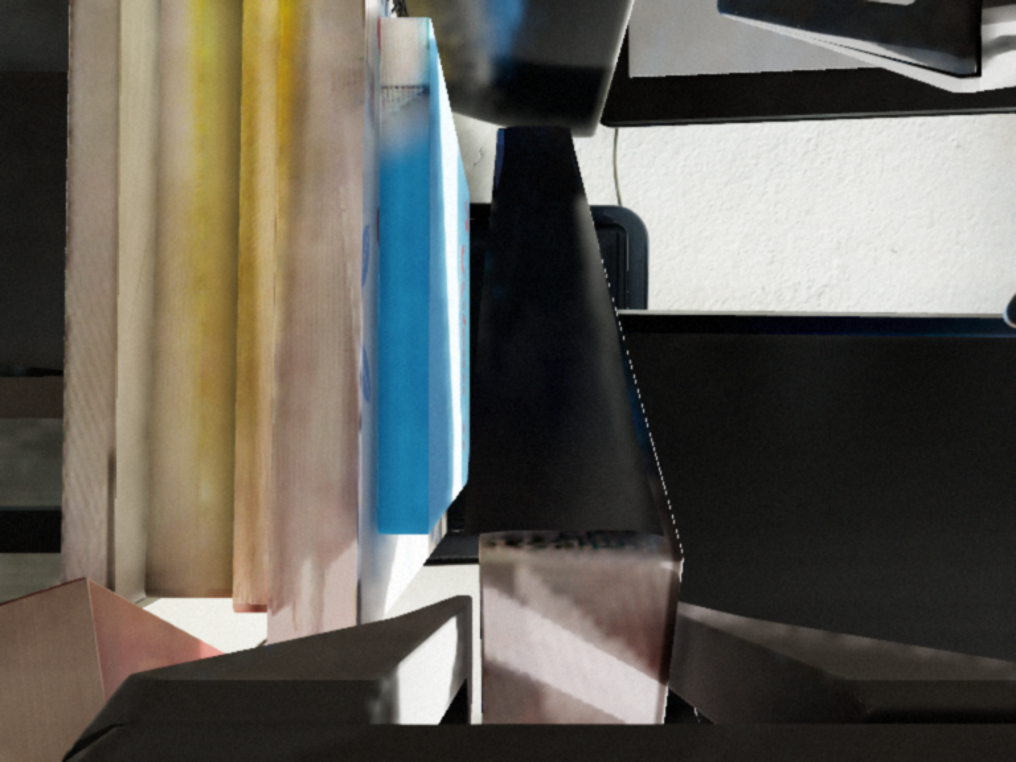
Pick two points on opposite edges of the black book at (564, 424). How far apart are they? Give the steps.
Real size ≈ 2.5 cm
Opposite edges: (470, 424), (646, 424)
Apparent size = 646 - 470 = 176 px
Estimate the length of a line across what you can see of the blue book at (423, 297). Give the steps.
Real size ≈ 15.5 cm
Opposite edges: (422, 534), (426, 17)
Apparent size = sqrt((426 - 422)^2 + (534 - 17)^2) = 517 px
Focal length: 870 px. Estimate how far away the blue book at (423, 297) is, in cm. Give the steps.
Depth = focal length * real size / apparent size = 870 * 15.5 / 517 = 26.1 cm
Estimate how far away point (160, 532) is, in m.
0.239
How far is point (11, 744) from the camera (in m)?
0.163
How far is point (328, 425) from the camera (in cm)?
23.3
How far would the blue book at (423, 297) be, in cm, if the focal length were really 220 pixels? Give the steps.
Depth = focal length * real size / apparent size = 220 * 15.5 / 517 = 6.6 cm
